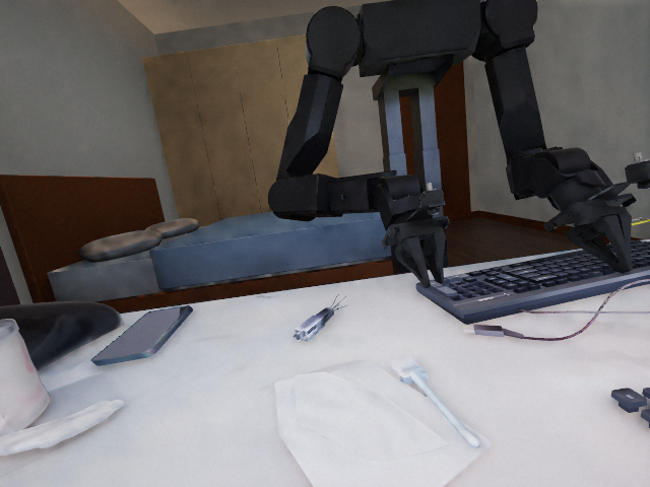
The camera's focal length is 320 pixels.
> Depth reading at the spot at x=37, y=432?
Roughly 11.7 inches.
> Guess how far the small cleaning brush located at x=407, y=364 is from the lens.
Roughly 12.9 inches.
> Where along the depth axis is the black keyboard located at x=464, y=306, counting from the camera?
Roughly 16.2 inches.
> Of the spot at x=115, y=401 and the phone located at x=124, y=349, is the latter farther from the camera? Reply YES or NO.
YES.
> quick check: the flat white sheet located at x=335, y=404 or the spot at x=60, y=318 closer to cam?
The flat white sheet located at x=335, y=404.
